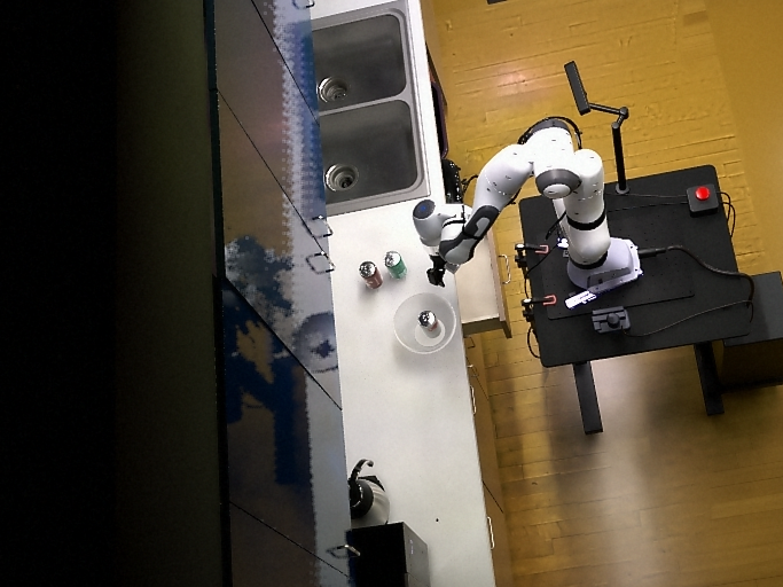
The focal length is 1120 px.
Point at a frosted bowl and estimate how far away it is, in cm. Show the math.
Location: (441, 306)
Endpoints: (393, 323), (455, 323)
Apparent size = 455 − 393 = 62 px
Physical size ≈ 19.6 cm
Distance = focal length × physical size / apparent size = 1120 × 19.6 / 62 = 354.1 cm
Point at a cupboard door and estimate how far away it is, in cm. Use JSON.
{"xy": [267, 462], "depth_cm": 220.3}
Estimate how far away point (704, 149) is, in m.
4.565
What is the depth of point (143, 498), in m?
1.653
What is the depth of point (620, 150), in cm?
339.0
